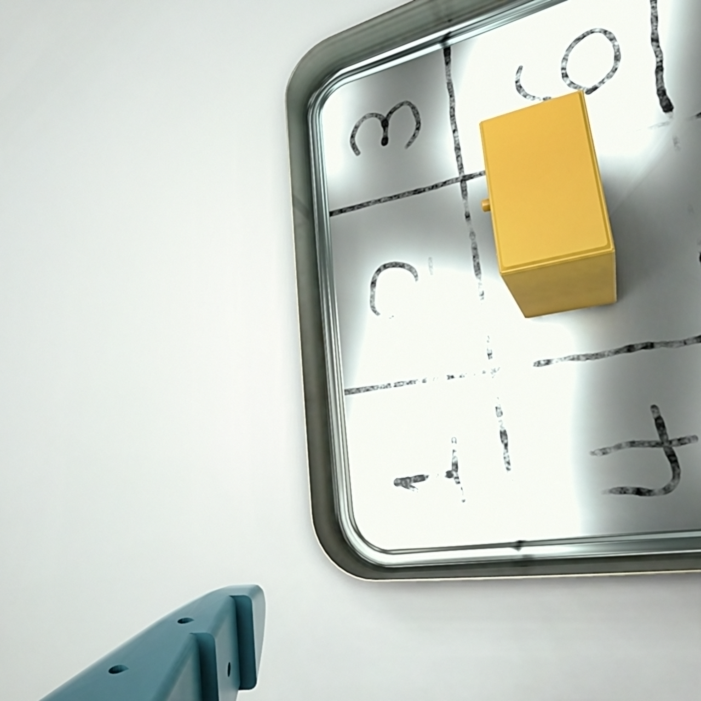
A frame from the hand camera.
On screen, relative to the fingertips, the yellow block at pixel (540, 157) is higher.
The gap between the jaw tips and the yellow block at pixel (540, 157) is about 101 millimeters.
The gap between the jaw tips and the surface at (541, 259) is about 81 millimeters.
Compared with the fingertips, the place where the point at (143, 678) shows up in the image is lower.
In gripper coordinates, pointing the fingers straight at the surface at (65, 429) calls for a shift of 118 millimeters to the left and 11 millimeters down.
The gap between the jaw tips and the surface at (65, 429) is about 195 millimeters.
